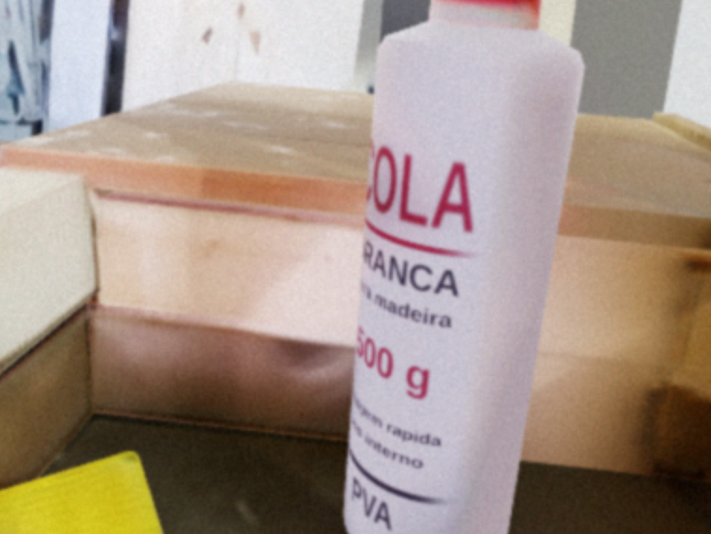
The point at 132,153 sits 27.7 cm from the camera.
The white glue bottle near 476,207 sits 19.3 cm from the camera.
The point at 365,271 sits 22.3 cm from the camera.
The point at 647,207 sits 25.6 cm from the camera.
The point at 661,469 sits 29.7 cm from the camera.
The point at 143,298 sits 28.9 cm from the camera.
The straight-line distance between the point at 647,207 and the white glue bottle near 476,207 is 9.8 cm.
